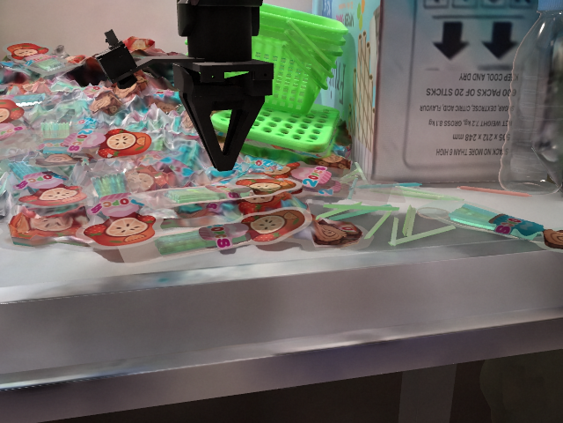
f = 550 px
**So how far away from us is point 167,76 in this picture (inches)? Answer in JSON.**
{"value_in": 33.5}

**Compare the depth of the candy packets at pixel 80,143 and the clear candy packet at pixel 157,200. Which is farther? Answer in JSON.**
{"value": "candy packets"}

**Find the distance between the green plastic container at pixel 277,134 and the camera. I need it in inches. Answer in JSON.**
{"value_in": 25.6}

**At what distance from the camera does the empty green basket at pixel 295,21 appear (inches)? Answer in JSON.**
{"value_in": 26.8}

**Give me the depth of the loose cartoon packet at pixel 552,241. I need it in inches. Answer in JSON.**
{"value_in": 18.3}

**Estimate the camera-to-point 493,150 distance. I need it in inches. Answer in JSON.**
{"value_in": 25.1}

